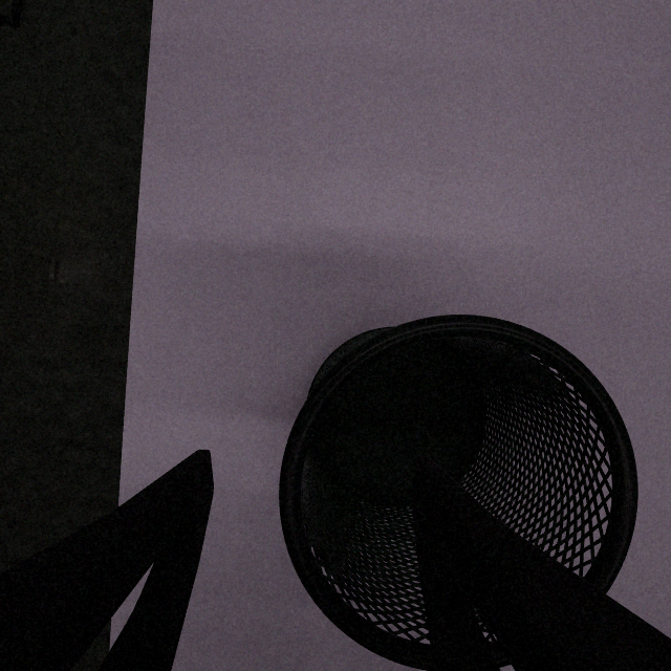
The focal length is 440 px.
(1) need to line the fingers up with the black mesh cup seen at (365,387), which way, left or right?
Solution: right
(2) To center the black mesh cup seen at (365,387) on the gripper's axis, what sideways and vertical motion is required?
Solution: 0.020 meters to the right, 0.030 meters down
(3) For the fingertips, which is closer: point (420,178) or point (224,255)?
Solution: point (224,255)
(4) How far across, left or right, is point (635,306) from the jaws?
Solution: 0.148 meters to the right
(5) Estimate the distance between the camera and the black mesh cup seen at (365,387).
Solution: 0.204 meters
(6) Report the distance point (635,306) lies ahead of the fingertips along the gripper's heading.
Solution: 0.106 meters
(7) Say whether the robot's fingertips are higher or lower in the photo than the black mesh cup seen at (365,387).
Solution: lower
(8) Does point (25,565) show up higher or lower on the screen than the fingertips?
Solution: lower
